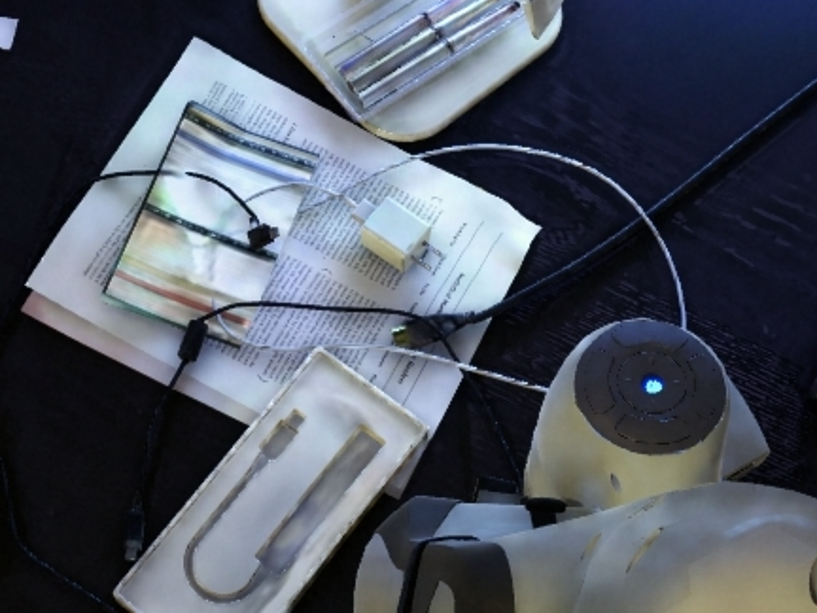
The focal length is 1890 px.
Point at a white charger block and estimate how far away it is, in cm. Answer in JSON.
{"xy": [403, 243], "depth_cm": 125.1}
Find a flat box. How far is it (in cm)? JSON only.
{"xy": [345, 460], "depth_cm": 121.9}
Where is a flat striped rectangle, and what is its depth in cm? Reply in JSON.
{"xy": [182, 256], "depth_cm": 126.2}
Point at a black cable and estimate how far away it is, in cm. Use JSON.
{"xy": [193, 335], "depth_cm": 123.2}
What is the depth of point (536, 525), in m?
0.86
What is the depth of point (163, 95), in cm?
130.7
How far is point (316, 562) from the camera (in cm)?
117.9
